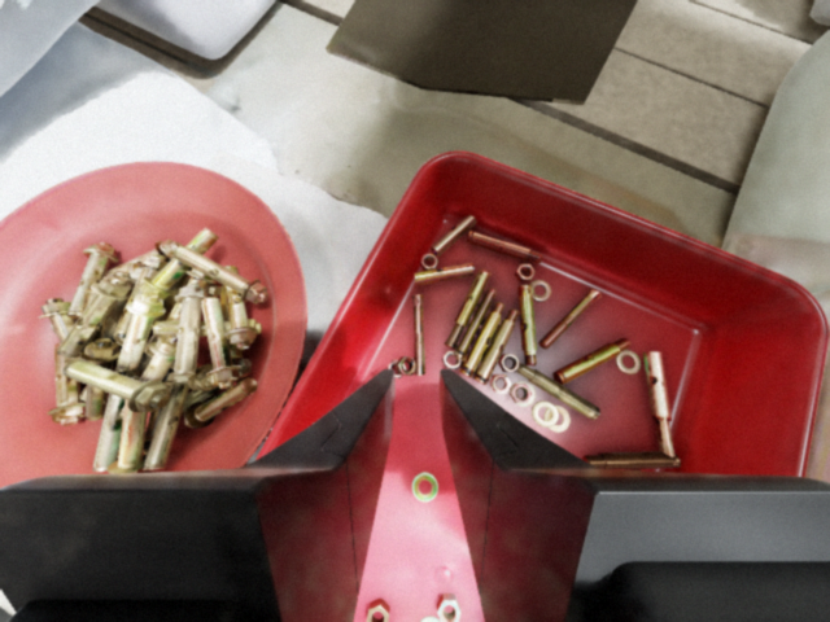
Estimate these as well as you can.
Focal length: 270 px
Relative to the jaws, the side-to-side position of the sleeve at column 436, row 246 is 1.4 cm to the right.
Measured in the wrist cam image, the whole bolt at column 149, row 398's vertical distance from the end effector's aim line is 2.4 cm down.
I need to move sideways to line up with the whole bolt at column 149, row 398, and the move is 13.1 cm to the left.
